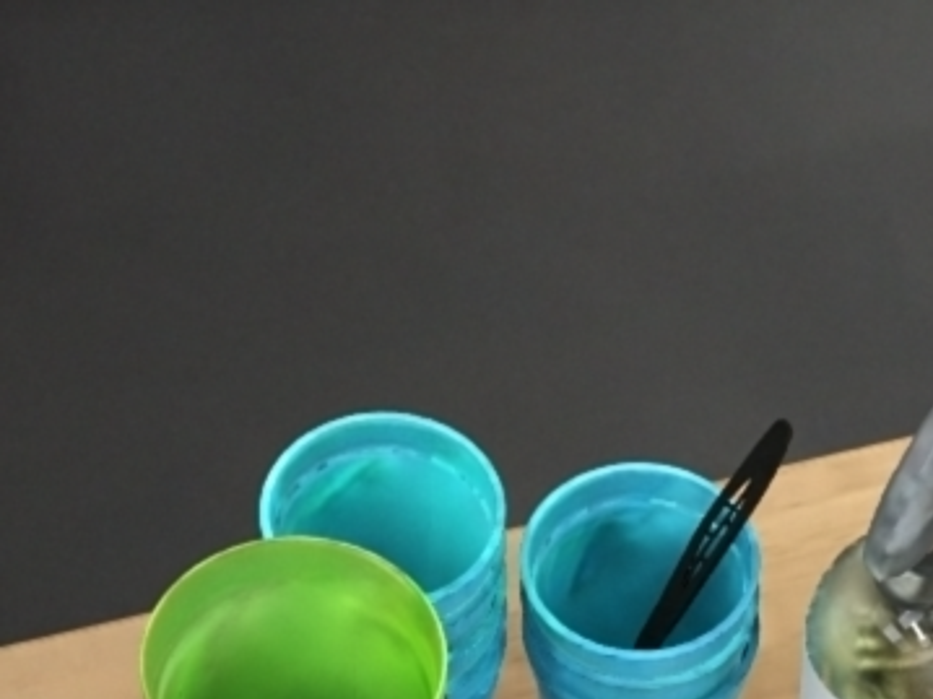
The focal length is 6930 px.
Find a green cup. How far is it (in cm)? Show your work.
Pixel: (253, 656)
Edge pixels: (140, 684), (446, 684)
Size in the image = 446 - 140 = 306 px
Physical size: about 9.1 cm
Depth = focal length * physical size / size in the image = 6930 * 9.1 / 306 = 206.1 cm
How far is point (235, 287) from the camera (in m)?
3.63
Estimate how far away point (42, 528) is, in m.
3.53
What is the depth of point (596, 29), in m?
3.75
